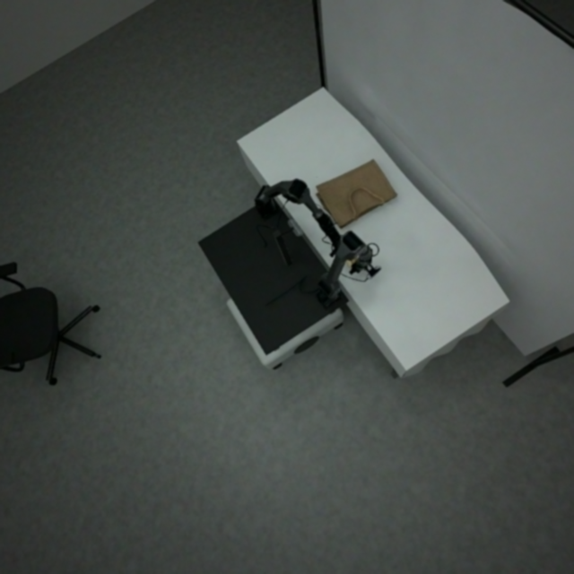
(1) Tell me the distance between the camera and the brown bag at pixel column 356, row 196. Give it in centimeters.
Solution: 228 cm
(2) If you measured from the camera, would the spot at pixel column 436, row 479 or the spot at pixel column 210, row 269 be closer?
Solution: the spot at pixel column 436, row 479
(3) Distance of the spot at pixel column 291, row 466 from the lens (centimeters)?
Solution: 263 cm
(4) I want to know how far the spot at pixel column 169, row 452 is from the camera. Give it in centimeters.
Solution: 277 cm
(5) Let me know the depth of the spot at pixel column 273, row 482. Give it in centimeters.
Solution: 261 cm
